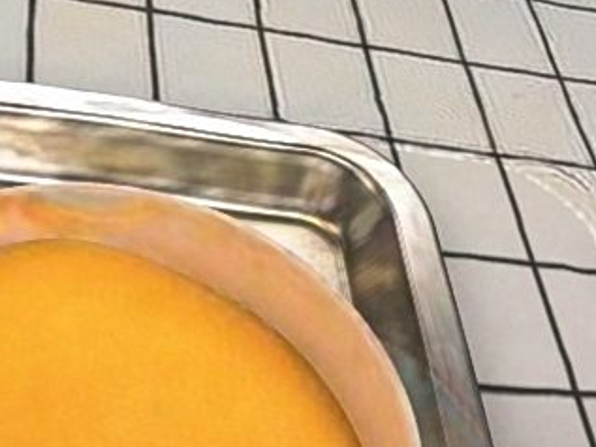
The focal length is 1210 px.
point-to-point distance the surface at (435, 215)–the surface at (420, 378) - 8 centimetres
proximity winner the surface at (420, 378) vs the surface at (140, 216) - the surface at (140, 216)
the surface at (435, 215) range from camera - 37 centimetres
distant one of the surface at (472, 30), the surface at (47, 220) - the surface at (472, 30)
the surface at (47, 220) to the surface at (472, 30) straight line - 24 centimetres
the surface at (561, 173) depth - 40 centimetres
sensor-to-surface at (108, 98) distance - 34 centimetres
